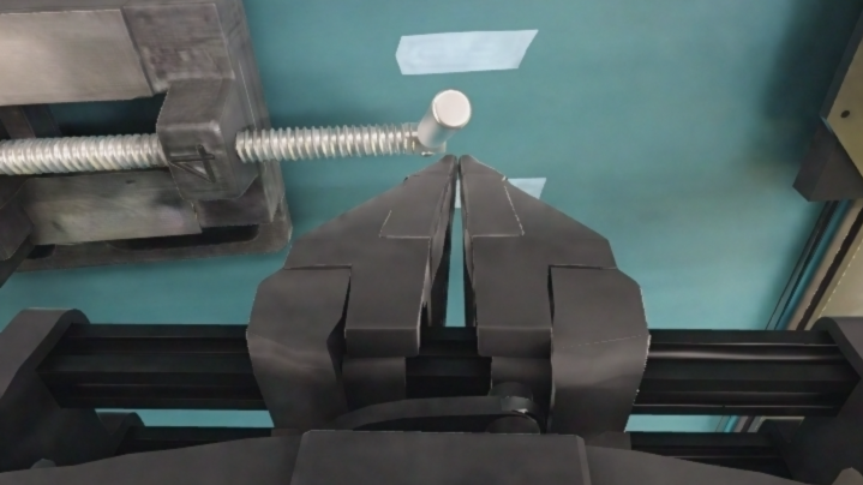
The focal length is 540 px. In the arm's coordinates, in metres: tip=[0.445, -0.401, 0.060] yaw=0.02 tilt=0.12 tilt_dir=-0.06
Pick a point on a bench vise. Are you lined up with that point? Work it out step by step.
Bench vise: at (197, 23)
Going straight down, the gripper lands at: (439, 64)
Error right in the picture ≈ -0.085 m
Error up in the picture ≈ 0.031 m
Picture right, in the arm's axes = (cos(yaw), sin(yaw)) = (cos(0.02), sin(0.02)) = (1.000, 0.020)
Picture up, in the arm's axes = (-sin(yaw), cos(yaw)) = (-0.020, 1.000)
Move = error right * picture right + error up * picture up = -0.085 * (1.000, 0.020) + 0.031 * (-0.020, 1.000) = (-0.086, 0.029) m
New position = tip + move = (0.445, -0.401) + (-0.086, 0.029) = (0.359, -0.372) m
Length of the move = sqrt((-0.086)^2 + 0.029^2) = 0.091 m
Lined up (within 0.02 m)? 0.091 >= 0.02, so no
